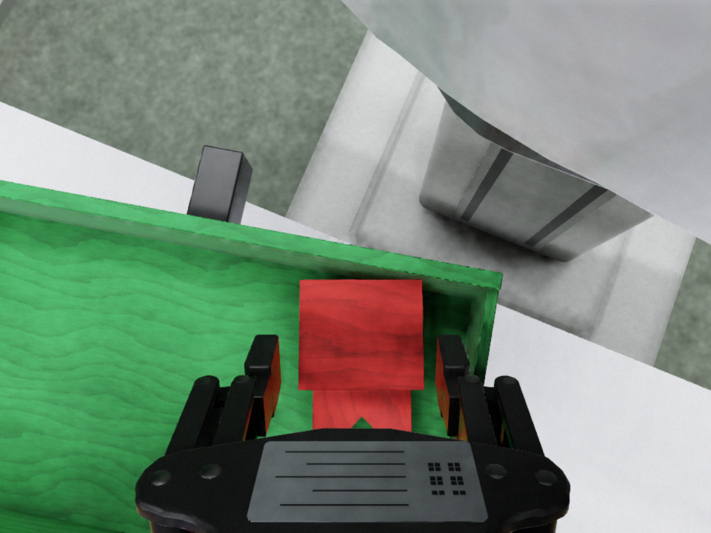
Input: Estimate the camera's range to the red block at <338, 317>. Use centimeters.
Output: 21.8cm
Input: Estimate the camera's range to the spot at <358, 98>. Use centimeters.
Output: 78.4cm
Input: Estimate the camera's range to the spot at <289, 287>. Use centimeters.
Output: 25.0cm
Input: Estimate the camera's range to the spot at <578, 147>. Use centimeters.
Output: 6.2cm
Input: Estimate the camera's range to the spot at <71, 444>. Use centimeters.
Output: 24.2cm
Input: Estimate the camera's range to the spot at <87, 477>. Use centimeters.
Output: 24.0cm
